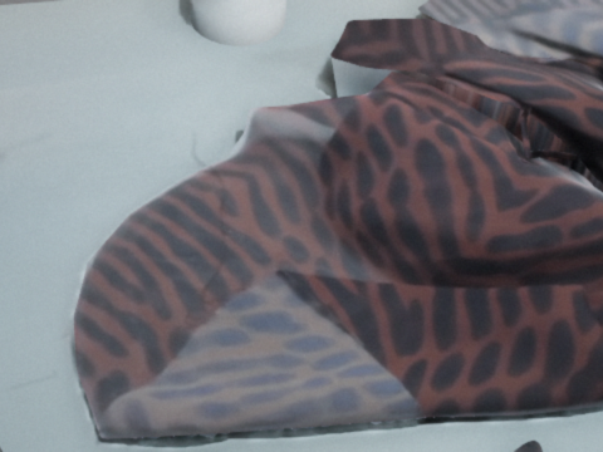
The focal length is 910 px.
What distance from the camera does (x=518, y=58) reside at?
14.59 inches

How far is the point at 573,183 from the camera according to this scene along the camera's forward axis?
30.4 centimetres

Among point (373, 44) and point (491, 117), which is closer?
point (491, 117)

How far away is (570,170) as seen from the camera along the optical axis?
1.107ft

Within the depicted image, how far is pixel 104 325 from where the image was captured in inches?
11.55

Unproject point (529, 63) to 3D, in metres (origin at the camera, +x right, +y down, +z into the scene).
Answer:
(0.092, -0.066, 0.367)

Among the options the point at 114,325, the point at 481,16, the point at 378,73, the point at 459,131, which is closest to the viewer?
the point at 114,325

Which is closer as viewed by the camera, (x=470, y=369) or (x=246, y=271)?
(x=470, y=369)

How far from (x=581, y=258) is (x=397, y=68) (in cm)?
10.5

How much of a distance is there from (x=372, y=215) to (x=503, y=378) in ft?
0.246

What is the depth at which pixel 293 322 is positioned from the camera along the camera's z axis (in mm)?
296

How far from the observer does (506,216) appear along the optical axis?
0.990ft

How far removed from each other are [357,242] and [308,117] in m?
0.055

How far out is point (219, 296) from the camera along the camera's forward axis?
302 mm

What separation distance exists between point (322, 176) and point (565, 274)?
0.313 feet

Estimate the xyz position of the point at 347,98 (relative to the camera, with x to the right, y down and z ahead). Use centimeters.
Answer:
(1.7, -4.8, 34.4)

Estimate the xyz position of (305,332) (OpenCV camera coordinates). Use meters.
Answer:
(0.001, 0.034, 0.293)

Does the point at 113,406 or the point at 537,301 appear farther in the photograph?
the point at 537,301

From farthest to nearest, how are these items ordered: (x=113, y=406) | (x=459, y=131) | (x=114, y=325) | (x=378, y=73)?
(x=378, y=73) > (x=459, y=131) > (x=114, y=325) > (x=113, y=406)

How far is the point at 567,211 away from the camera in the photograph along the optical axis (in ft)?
0.971

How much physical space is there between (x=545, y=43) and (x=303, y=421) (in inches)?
8.09

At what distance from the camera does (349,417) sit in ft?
0.894

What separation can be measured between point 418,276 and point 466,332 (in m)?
0.026
